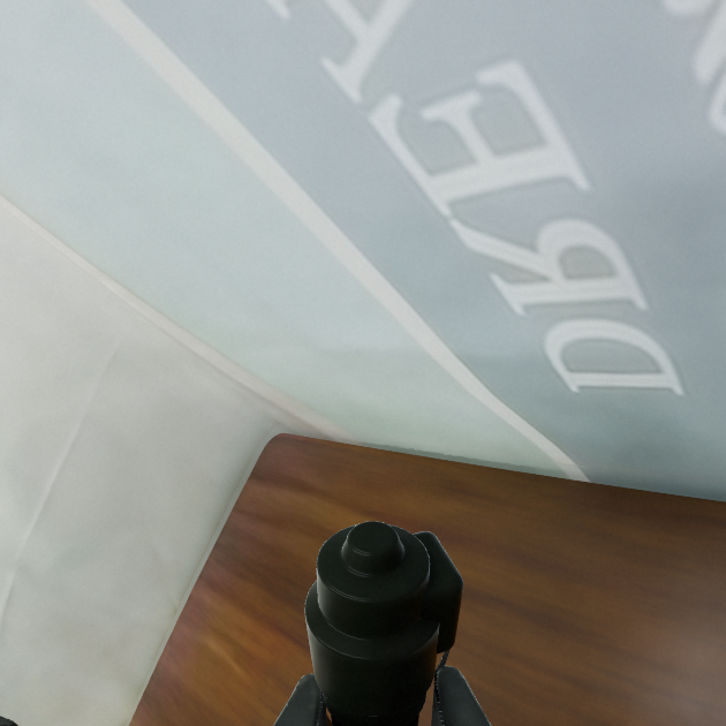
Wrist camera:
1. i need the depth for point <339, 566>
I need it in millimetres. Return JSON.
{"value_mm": 65}
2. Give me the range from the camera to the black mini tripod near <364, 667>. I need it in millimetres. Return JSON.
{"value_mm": 63}
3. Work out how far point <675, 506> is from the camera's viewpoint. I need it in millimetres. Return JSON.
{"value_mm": 250}
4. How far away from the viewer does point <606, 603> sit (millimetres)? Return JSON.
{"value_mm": 245}
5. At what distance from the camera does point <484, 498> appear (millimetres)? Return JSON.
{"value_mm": 336}
